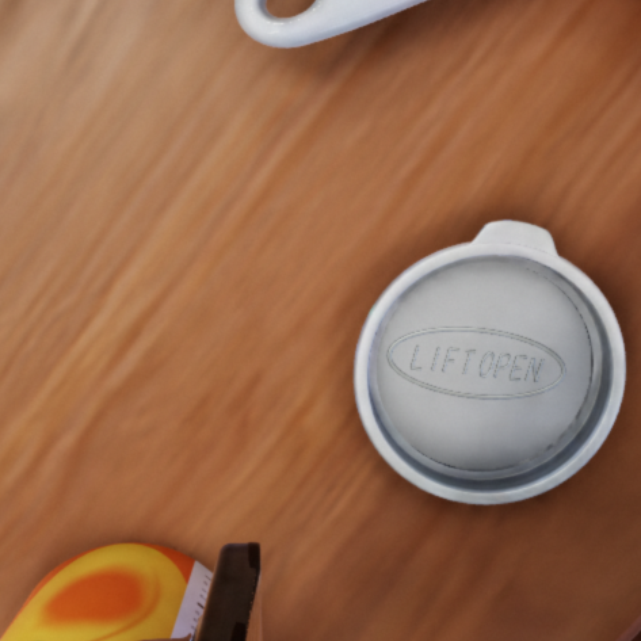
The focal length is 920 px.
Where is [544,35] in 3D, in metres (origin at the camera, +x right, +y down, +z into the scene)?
(0.052, -0.065, 0.216)

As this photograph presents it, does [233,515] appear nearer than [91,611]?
No

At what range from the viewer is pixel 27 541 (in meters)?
0.244

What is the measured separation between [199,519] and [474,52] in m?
0.136

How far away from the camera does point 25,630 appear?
20.6cm

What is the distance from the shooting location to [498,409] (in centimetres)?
23.2

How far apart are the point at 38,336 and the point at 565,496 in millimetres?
142

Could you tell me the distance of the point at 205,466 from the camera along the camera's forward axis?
0.783ft

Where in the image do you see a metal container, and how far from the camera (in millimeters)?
[495,361], 229 millimeters

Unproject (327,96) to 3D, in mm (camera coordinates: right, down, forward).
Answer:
(2, -52, 219)

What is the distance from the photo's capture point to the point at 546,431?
233 mm

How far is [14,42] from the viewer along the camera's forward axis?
218mm

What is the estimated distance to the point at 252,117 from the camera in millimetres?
221

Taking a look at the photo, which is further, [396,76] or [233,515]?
[233,515]

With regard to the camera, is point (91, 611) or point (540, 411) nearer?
point (91, 611)

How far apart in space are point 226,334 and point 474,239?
0.215 ft

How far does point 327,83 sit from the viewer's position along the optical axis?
0.219 m

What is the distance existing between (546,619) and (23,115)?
7.34 inches
